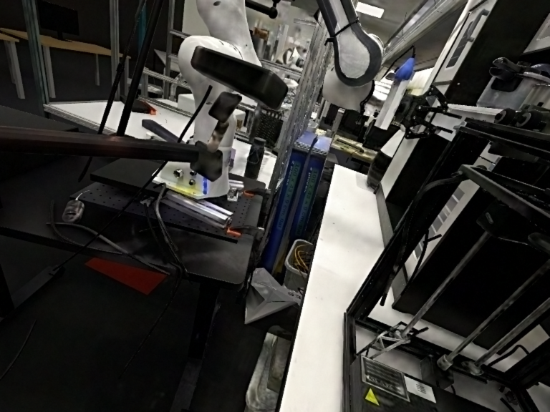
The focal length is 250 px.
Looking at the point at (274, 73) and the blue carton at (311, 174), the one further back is the blue carton at (311, 174).
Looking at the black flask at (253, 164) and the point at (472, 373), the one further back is the black flask at (253, 164).
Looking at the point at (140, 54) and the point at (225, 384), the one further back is the point at (225, 384).
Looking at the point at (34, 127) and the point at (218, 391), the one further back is the point at (218, 391).
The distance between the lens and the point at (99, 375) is 109.4 cm.
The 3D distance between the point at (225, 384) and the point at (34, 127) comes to 127.3 cm.
